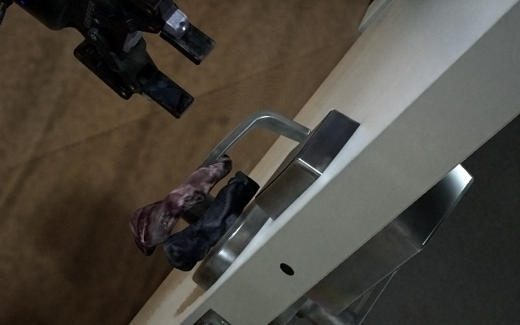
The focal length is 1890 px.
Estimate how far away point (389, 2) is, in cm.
258.1
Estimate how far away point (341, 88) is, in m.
1.936
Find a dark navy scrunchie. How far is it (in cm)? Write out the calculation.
Pixel: (207, 229)
Edges: (169, 263), (255, 182)
Apparent size = sqrt((255 - 169)^2 + (263 - 182)^2) = 118 px
Physical size: about 8.9 cm
Distance from the camera = focal length * physical size / apparent size = 1890 * 8.9 / 118 = 142.6 cm
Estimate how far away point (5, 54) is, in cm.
248.1
